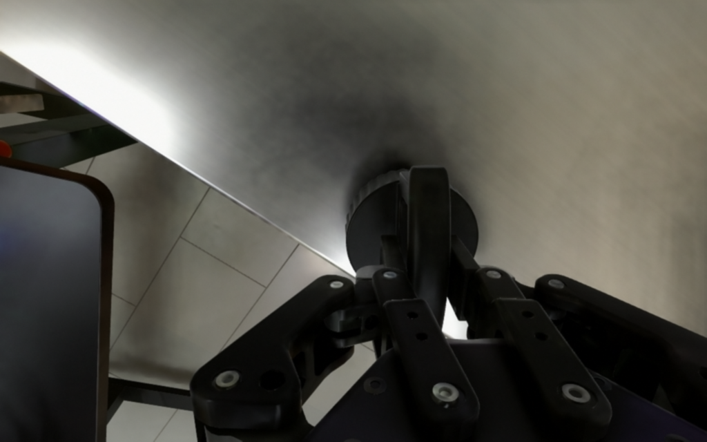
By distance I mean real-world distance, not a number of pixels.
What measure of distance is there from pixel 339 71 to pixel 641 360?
0.536 ft

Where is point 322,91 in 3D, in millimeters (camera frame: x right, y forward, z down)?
(-15, 187, -64)

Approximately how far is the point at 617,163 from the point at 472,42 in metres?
0.102

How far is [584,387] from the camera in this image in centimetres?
7.5

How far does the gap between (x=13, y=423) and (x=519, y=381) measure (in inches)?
21.92

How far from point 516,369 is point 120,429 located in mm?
1767

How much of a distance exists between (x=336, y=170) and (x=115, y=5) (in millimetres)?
127

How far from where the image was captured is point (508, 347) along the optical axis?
0.316ft

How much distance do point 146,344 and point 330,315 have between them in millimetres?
1400

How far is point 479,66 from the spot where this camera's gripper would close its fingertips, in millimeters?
97

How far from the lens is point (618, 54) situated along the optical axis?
0.596ft

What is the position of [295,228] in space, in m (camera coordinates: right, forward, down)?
(-0.033, 0.212, 0.004)

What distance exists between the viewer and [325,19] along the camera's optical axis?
0.576 feet

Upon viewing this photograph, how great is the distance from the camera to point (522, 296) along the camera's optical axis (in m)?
0.114

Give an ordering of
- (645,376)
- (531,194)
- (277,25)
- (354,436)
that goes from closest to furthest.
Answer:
(354,436) < (645,376) < (277,25) < (531,194)

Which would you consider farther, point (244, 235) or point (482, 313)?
point (244, 235)

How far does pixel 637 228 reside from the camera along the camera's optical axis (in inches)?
8.39

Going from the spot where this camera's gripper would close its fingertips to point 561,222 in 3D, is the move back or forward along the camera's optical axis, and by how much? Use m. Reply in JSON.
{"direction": "forward", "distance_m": 0.038}

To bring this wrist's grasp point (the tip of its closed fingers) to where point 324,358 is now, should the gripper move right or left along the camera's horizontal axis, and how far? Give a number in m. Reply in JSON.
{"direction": "left", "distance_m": 0.039}

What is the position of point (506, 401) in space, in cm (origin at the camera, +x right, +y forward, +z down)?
(3.2, 8.0, 3.8)

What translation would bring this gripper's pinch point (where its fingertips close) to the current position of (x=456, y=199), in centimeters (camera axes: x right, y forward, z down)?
(2.1, 1.0, -2.6)

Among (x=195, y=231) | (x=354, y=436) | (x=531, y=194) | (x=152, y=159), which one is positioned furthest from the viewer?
(x=195, y=231)

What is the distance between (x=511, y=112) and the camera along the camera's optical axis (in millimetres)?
191

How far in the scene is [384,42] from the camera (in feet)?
0.588

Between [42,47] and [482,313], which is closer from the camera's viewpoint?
[482,313]

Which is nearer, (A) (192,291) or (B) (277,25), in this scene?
(B) (277,25)

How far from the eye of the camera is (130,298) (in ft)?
3.970
